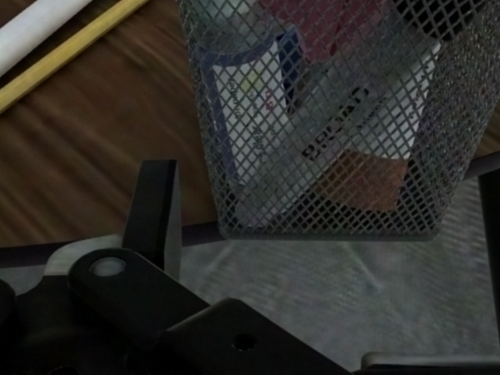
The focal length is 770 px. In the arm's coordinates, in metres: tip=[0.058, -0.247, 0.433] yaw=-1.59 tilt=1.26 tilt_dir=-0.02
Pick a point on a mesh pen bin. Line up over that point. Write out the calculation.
Mesh pen bin: pixel (301, 227)
Where the gripper would land: below the image
Error right in the image: about -0.013 m
Error up in the image: about 0.035 m
Image right, in the arm's axes = (cos(yaw), sin(yaw)) = (cos(-1.59), sin(-1.59)) = (-0.019, -1.000)
Image up, in the arm's axes = (-sin(yaw), cos(yaw)) = (1.000, -0.019)
Move = error right * image right + error up * image up = -0.013 * (-0.019, -1.000) + 0.035 * (1.000, -0.019) = (0.035, 0.012) m
Goal = tip + move = (0.058, -0.247) + (0.035, 0.012) = (0.093, -0.235) m
Distance to move = sqrt(0.035^2 + 0.012^2) = 0.037 m
Already lined up (within 0.02 m)? 0.037 >= 0.02, so no
